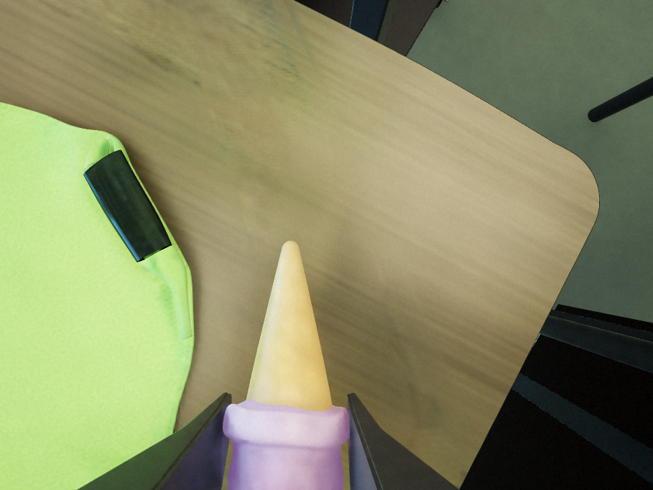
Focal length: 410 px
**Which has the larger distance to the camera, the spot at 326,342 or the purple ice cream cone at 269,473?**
the spot at 326,342

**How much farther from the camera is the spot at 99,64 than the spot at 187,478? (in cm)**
9.4 cm

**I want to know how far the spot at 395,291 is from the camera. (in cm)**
19.1 cm

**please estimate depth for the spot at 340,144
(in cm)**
19.2 cm

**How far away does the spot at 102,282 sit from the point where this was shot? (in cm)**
18.6 cm

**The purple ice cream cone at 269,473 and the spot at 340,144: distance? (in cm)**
13.8 cm

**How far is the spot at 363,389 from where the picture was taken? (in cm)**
19.0 cm

